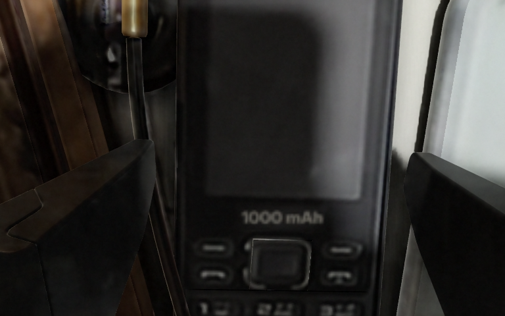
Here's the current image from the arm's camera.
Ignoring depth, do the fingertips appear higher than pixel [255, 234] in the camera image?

yes

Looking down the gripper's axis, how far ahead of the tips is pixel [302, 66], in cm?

1

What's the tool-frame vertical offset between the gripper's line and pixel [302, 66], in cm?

up 2

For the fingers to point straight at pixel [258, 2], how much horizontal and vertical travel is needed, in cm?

left 1 and up 3

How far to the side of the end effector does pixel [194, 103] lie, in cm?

left 2

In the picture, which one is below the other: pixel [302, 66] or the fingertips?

the fingertips

